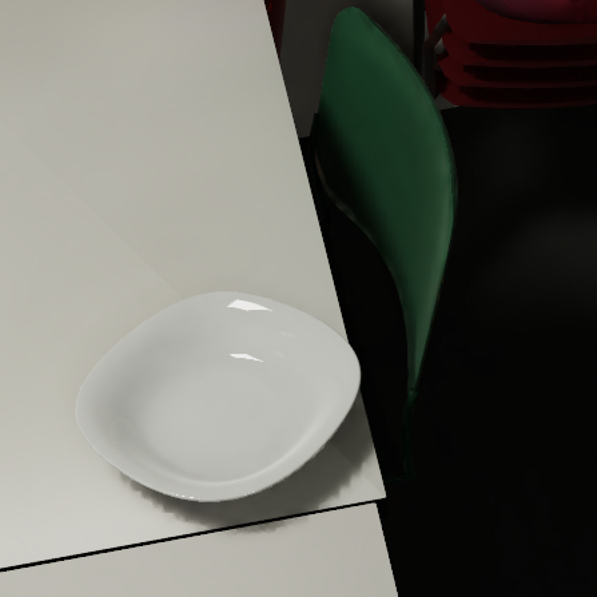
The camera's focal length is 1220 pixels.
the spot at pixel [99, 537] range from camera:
36 inches.
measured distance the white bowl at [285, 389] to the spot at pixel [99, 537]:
8 inches.
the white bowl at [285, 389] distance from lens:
39 inches.
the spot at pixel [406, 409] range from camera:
46 inches.
